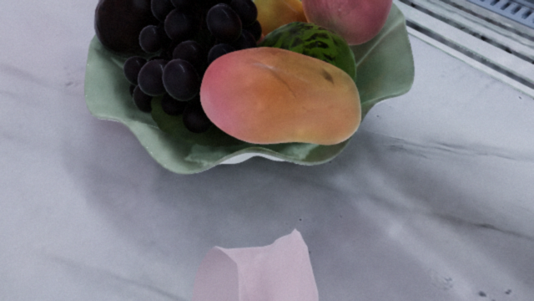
In the real world, the longest dimension of the yellow red mango at x=274, y=79 is about 0.076 m.
The real-world width of the yellow red mango at x=274, y=79 is close to 0.045 m.
